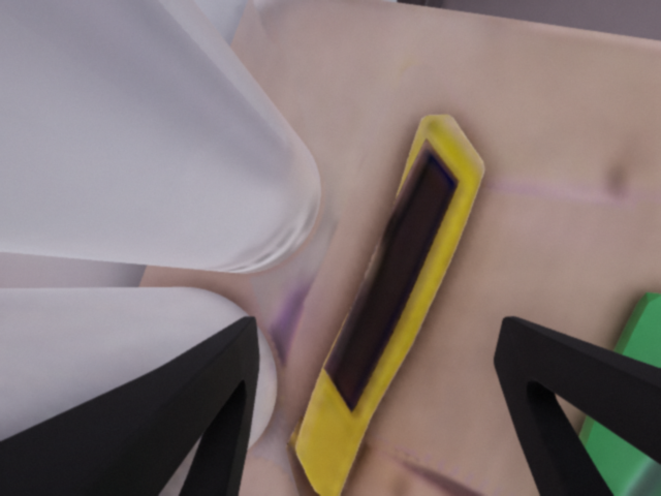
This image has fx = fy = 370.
(1) For this frame, decide whether the end effector is aligned with the yellow utility knife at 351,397 to within 3 cm. Return a boolean.
Solution: false
(2) What is the depth value of the yellow utility knife? Use cm.
Solution: 13.2
(3) In the wrist view, how should the gripper be shifted to sit in line with the point at 443,151? Use cm. Use signs: + is right and down.
Solution: [3.0, -3.3]
(4) left or right of the jaws: the point at 573,329
Solution: right
(5) What about the point at 360,72, within 5 cm of the jaw tips? Return a boolean.
Solution: false
(6) How far ahead, along the approach direction, is the point at 443,151 from the gripper fingers? Use cm.
Solution: 6.5
